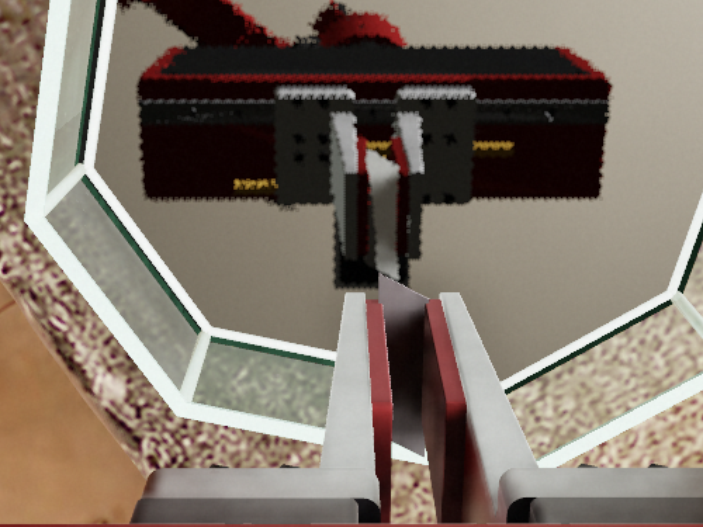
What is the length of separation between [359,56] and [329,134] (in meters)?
0.02

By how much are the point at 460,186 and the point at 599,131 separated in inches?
1.24

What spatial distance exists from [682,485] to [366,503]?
0.03m

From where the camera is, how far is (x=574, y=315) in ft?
0.75

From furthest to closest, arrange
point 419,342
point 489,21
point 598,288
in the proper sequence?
point 598,288
point 489,21
point 419,342

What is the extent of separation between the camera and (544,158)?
8.53 inches

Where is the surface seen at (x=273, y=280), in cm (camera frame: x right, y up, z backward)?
(-1.8, -0.4, -22.6)

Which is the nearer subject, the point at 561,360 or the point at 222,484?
the point at 222,484

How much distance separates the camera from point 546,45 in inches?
8.22

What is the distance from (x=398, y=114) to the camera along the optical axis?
0.21 metres

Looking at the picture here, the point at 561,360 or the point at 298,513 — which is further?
the point at 561,360

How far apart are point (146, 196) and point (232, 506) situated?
0.412 ft

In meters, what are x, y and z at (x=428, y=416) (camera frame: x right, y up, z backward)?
(0.013, -0.026, -0.170)

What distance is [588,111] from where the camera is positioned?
0.700ft

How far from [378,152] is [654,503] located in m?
0.12

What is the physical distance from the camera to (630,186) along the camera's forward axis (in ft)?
0.72

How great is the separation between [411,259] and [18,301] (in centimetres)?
9.2

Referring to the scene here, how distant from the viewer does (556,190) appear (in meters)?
0.22

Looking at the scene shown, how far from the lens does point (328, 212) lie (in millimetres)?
220

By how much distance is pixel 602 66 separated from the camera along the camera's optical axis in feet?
0.69

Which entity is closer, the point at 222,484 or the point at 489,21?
the point at 222,484

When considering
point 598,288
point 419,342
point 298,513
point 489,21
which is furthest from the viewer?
point 598,288

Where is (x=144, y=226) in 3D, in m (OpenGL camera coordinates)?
(-0.046, 0.008, -0.221)
